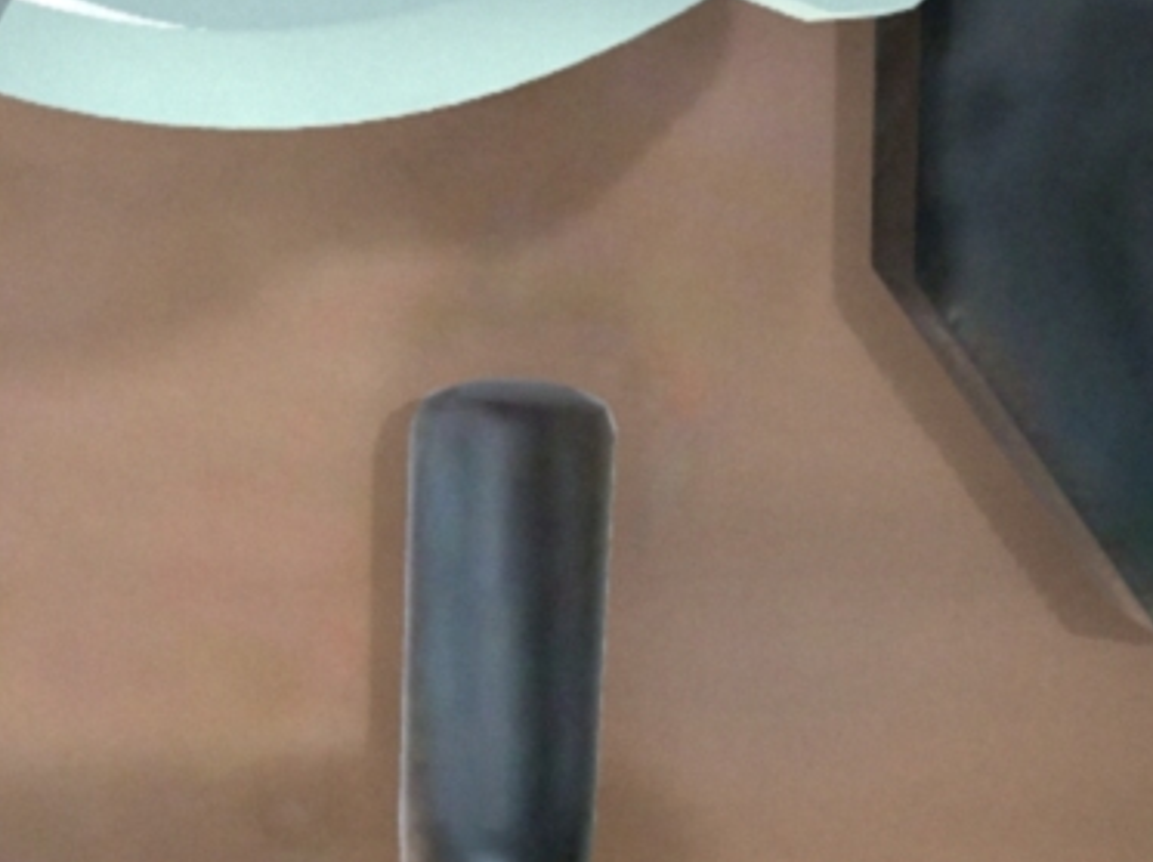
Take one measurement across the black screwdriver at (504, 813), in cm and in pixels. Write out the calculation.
Real span ≈ 1.8 cm
Opposite edges: (399, 811), (596, 816)
Span in pixels = √((596 - 399)² + (816 - 811)²) = 197 px
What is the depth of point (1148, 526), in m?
0.11
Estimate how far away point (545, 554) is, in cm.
10.0
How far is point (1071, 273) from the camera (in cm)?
10.0
